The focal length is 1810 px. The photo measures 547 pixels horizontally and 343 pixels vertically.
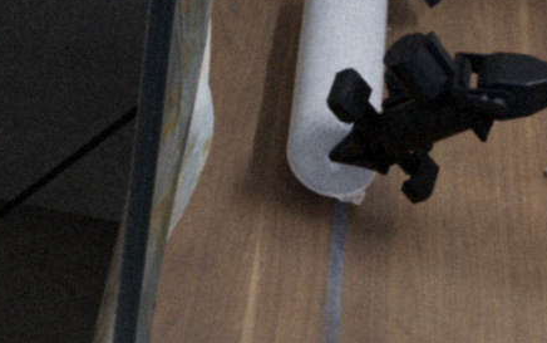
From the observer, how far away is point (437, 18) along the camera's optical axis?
105.80 inches

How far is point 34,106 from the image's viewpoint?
11.120 feet

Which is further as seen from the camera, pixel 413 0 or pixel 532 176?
pixel 413 0

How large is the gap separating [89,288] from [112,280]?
1.305 metres

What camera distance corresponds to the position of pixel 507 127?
98.62 inches

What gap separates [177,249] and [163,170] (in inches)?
6.01

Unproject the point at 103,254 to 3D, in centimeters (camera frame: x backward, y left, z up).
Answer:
(-346.3, 32.6, -15.9)

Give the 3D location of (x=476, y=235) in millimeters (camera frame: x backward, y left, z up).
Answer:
(-2313, -259, -82)

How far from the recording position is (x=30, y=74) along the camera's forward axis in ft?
10.978

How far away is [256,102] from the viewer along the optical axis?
8.044ft

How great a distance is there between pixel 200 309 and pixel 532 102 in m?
0.455

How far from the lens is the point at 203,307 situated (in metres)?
2.126

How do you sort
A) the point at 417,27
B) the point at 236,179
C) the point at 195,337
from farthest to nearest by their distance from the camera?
the point at 417,27 → the point at 236,179 → the point at 195,337

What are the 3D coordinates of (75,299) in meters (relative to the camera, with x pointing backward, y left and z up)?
(-3.355, 0.367, -0.238)

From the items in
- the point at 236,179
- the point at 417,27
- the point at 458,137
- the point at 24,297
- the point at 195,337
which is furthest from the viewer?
the point at 24,297

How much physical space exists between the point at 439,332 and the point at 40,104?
1.415 meters

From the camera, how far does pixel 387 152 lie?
218.8 centimetres

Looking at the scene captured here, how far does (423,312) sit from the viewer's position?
2184 millimetres

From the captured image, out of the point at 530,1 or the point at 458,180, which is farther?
the point at 530,1

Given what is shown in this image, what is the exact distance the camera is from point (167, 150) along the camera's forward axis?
2.111 m

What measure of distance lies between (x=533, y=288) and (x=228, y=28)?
0.614 m

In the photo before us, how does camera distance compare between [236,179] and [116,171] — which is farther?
[116,171]

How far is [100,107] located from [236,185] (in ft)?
3.645
